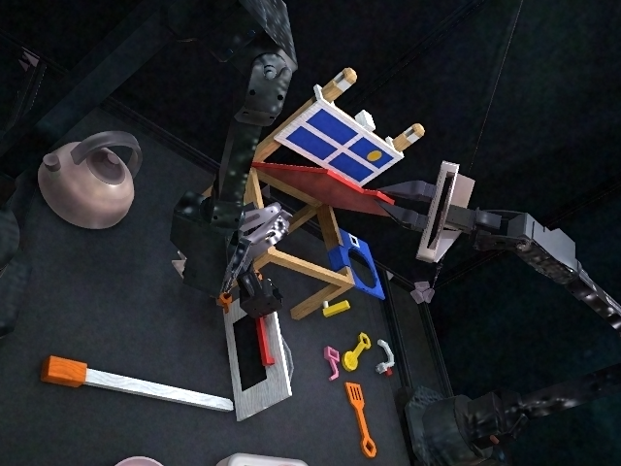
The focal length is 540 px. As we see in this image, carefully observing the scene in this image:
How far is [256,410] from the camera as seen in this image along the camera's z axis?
0.73 meters

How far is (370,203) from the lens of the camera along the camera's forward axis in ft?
2.86

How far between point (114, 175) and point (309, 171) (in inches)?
10.67

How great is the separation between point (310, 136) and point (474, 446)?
2.131ft

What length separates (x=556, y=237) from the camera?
80.2cm

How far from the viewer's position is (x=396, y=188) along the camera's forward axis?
811 mm

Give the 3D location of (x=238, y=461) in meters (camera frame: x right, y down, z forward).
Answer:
(-0.093, 0.293, 0.696)

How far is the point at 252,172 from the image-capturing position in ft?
2.90

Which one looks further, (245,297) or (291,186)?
(291,186)

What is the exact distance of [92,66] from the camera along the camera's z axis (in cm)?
39.3

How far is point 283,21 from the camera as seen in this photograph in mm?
402

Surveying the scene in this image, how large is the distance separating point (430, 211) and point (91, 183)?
0.47 meters

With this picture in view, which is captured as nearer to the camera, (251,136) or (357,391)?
(251,136)

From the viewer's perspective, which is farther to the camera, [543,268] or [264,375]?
[543,268]

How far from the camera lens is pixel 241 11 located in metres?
0.34

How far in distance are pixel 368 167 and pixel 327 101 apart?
0.594 feet

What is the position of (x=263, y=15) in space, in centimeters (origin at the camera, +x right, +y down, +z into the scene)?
(-3.1, -14.1, 35.2)
